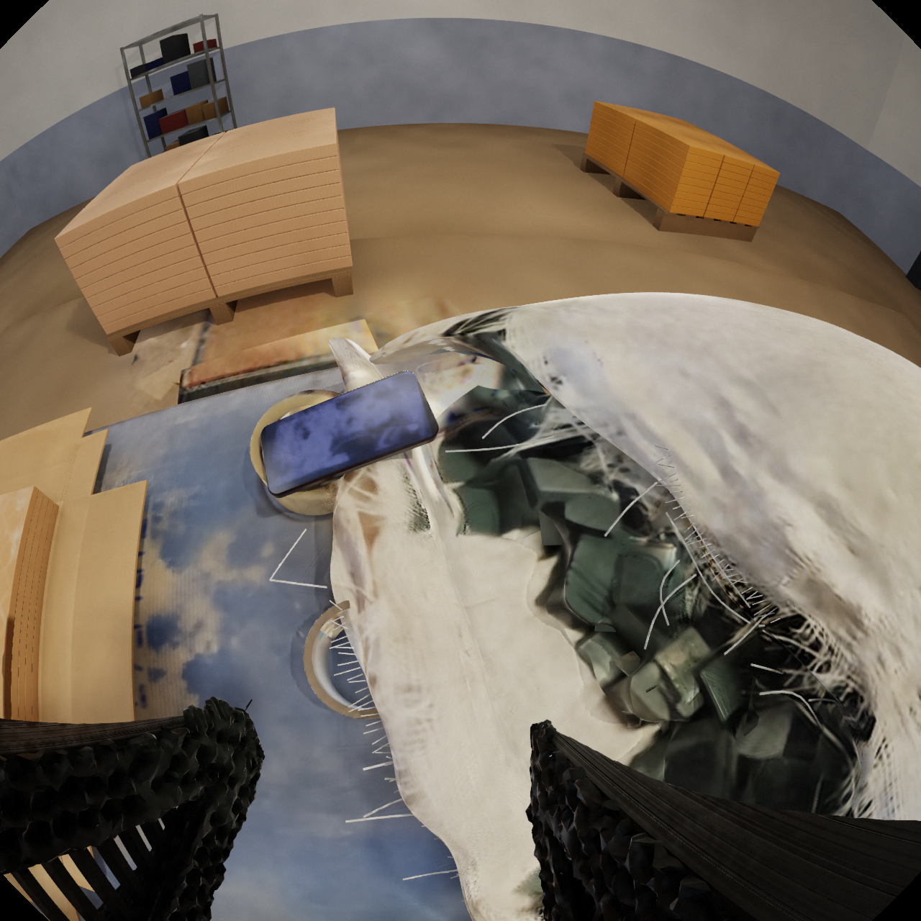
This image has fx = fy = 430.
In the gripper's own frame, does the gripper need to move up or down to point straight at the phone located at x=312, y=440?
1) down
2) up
2

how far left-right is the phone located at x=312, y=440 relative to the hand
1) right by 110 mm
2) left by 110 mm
2

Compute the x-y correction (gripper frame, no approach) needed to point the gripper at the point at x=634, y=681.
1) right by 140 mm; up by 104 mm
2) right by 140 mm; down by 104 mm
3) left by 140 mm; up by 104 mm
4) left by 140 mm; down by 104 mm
2

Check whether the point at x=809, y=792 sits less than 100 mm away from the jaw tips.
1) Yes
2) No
2

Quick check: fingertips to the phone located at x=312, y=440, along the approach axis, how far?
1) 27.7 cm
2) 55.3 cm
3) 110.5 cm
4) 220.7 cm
1

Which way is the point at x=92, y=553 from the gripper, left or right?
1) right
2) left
2

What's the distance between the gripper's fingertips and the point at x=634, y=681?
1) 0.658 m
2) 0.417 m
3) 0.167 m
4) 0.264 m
4

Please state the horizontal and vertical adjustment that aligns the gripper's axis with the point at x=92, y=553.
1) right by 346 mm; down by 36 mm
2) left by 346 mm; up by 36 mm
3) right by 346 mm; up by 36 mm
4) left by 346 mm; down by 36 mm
4

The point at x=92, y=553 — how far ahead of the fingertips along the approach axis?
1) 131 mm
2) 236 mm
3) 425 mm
2

